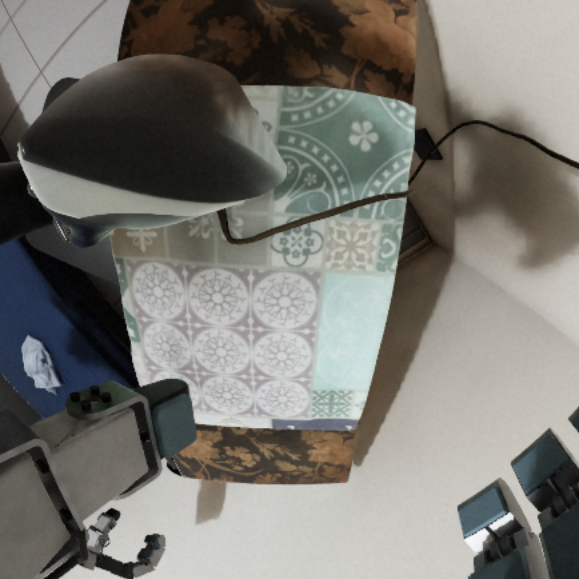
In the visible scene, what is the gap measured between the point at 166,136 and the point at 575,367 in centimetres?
71.3

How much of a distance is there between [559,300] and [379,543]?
581 millimetres

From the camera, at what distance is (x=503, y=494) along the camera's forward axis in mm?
89

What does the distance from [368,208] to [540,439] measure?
0.28 meters

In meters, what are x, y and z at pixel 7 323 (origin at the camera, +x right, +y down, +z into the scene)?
(-1.165, 0.141, 0.897)

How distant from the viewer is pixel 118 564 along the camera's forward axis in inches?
15.70

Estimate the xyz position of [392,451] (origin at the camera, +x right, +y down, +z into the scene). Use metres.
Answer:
(0.214, 0.350, 0.574)

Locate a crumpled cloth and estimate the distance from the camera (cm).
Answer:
(36, 356), 90.3 cm

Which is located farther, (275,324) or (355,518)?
(355,518)

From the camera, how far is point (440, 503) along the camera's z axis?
411mm

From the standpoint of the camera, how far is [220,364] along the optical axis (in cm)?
40.4

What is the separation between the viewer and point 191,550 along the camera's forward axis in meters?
0.62

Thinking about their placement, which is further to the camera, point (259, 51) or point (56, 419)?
point (259, 51)

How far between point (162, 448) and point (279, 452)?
456 mm

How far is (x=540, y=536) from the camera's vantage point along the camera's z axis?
0.188 ft

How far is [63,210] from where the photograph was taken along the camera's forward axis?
0.309ft

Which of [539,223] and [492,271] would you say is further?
[492,271]

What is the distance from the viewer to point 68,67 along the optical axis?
34.97 inches
